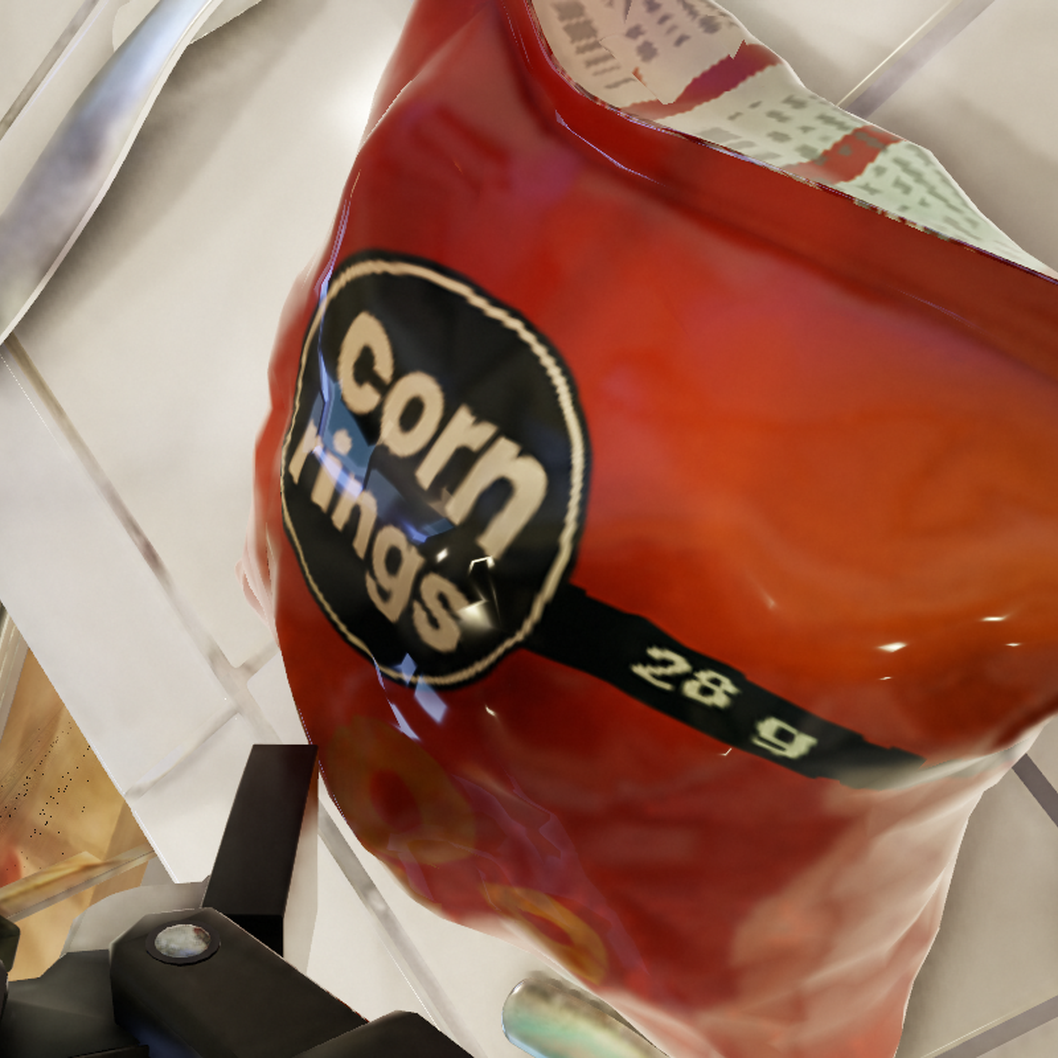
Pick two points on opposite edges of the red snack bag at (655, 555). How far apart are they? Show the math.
Real span ≈ 9.8 cm
Edge pixels: (403, 891), (946, 170)
Span in pixels = √((946 − 403)² + (891 − 170)²) = 903 px
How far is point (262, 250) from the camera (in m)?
0.24
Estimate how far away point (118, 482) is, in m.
0.27
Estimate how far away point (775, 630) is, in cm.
12.3
